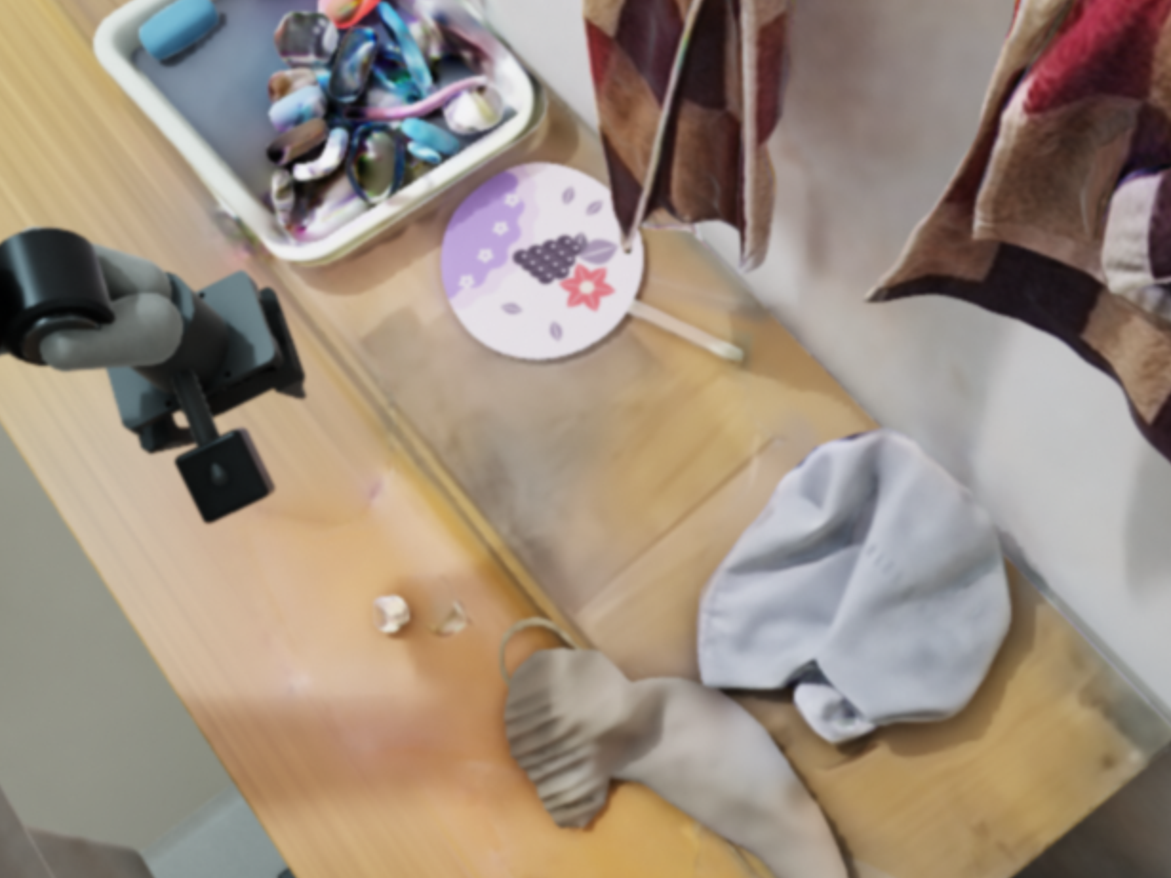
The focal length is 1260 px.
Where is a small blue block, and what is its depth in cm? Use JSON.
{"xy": [197, 14], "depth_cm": 112.0}
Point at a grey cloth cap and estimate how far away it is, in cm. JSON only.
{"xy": [920, 562], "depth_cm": 85.5}
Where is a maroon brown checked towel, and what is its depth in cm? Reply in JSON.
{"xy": [680, 29], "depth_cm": 65.8}
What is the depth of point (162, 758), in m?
1.803
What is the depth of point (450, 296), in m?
1.047
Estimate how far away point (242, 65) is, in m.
1.125
